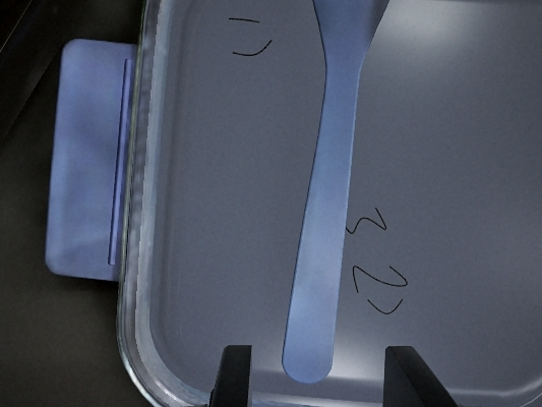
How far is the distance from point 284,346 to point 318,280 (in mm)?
26

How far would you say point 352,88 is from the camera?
196 millimetres

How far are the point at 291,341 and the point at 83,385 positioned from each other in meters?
0.079

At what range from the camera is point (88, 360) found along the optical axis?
0.215 m

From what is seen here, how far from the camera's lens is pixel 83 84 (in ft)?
0.629

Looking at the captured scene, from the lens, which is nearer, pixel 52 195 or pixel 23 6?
pixel 23 6

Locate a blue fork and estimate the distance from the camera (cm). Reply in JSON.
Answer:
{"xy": [346, 55], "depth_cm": 19.5}

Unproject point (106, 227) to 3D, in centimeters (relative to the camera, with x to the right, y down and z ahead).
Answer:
(-5.6, 0.8, 19.9)

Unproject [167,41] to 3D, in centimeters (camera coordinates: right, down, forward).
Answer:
(-3.6, -5.7, 20.7)

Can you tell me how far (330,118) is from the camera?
19.6cm

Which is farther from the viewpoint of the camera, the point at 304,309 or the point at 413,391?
the point at 304,309

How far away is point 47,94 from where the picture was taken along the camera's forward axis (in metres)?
0.216

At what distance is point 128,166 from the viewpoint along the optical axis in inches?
7.75

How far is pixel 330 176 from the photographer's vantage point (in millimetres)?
197

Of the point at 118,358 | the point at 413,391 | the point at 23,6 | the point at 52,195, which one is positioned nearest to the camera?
the point at 413,391

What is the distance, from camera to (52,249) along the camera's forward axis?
0.619ft

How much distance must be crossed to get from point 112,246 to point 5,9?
0.293ft

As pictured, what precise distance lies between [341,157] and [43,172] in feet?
0.357
